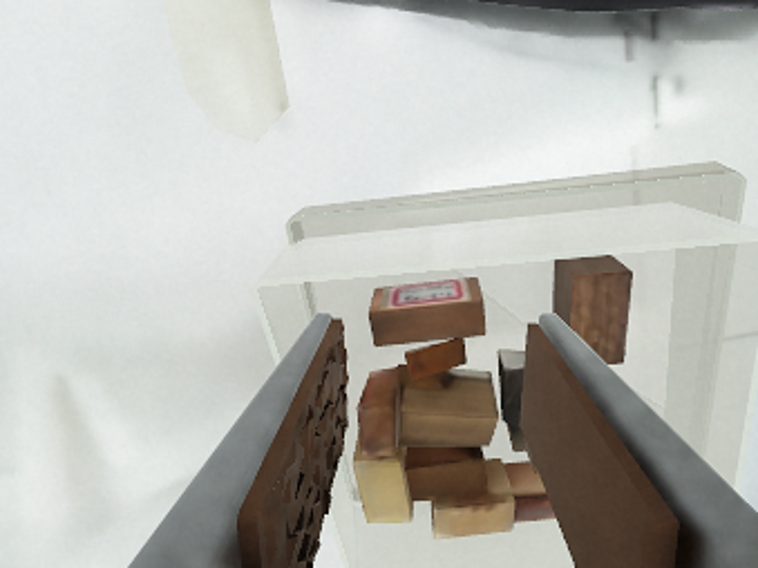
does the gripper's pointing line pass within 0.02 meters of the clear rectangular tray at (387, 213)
no

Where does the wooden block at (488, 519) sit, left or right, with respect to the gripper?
right

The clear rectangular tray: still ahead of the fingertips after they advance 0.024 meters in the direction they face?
yes

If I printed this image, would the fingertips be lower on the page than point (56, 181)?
yes

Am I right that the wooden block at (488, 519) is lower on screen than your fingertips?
yes

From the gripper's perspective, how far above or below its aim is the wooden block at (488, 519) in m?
0.078 down

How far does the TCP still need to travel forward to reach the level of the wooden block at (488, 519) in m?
0.035

